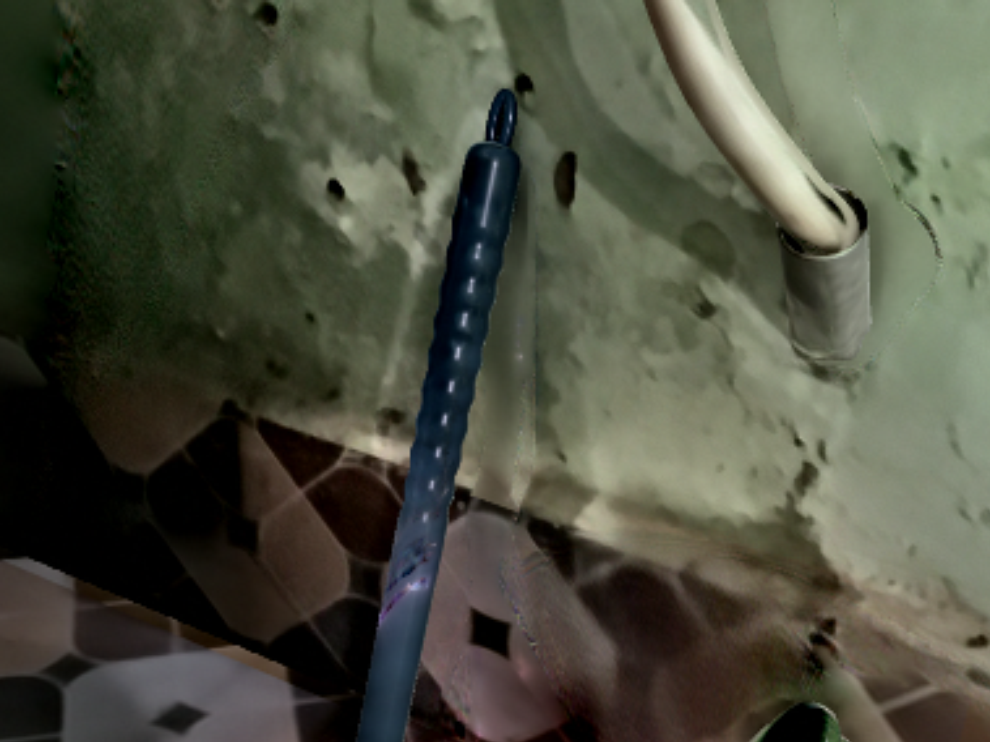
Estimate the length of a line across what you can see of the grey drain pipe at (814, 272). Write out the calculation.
Real span ≈ 3.9 cm
Edge pixels: (783, 275), (869, 269)
Span in pixels = √((869 − 783)² + (275 − 269)²) = 86 px
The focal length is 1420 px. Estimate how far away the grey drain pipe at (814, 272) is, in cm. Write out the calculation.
Distance from the camera = focal length × real span ÷ span in pixels = 1420 × 3.9 ÷ 86 = 64.4 cm
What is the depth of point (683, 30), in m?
0.566
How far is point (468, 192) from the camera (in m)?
0.727
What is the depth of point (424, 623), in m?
0.773
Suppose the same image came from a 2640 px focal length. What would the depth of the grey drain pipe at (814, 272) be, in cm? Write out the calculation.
Distance from the camera = focal length × real span ÷ span in pixels = 2640 × 3.9 ÷ 86 = 119.7 cm
